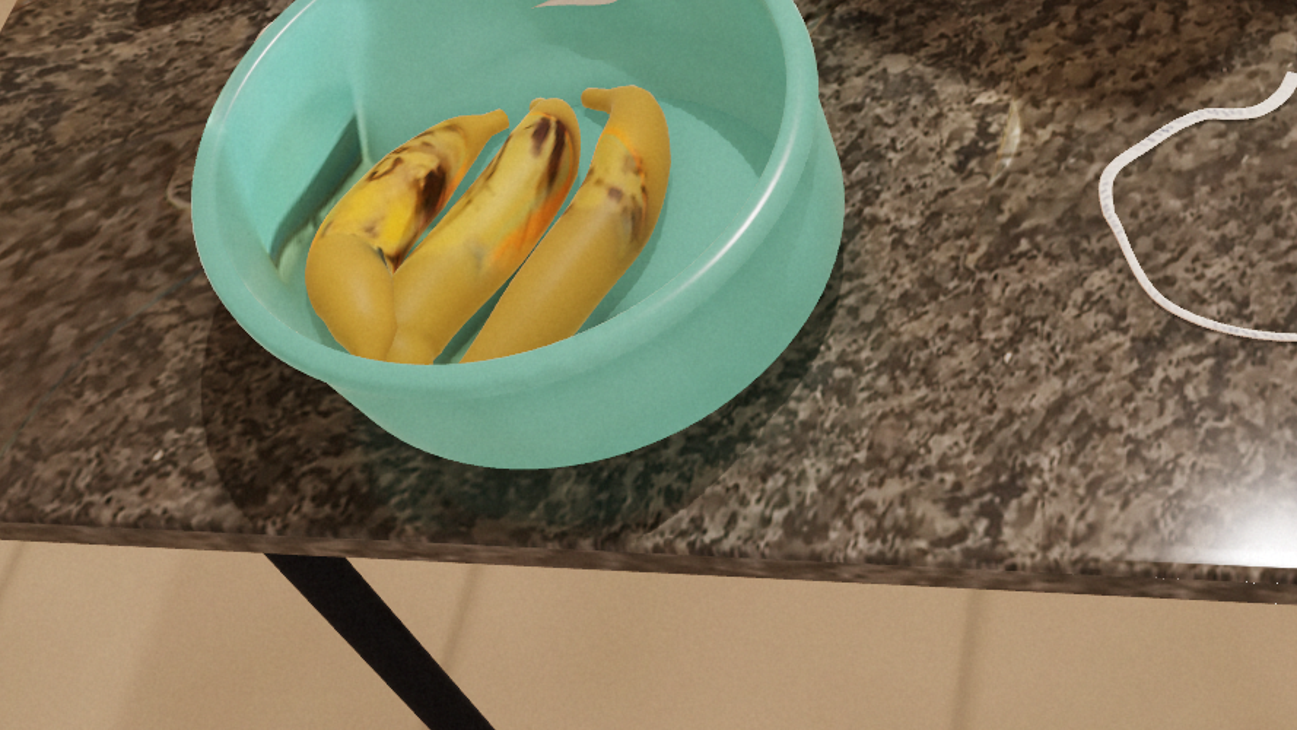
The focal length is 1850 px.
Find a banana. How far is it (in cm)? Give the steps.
Position in the image: (496, 243)
Edges: (449, 210), (519, 266)
Span in pixels = √((519 - 449)² + (266 - 210)²) = 90 px
True span ≈ 3.8 cm
Depth = focal length × true span / span in pixels = 1850 × 3.8 / 90 = 78.1 cm
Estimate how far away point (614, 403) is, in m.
0.710
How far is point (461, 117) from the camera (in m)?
0.849
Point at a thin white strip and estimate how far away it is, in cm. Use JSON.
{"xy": [1287, 88], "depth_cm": 82.0}
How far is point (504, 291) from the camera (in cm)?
81.5
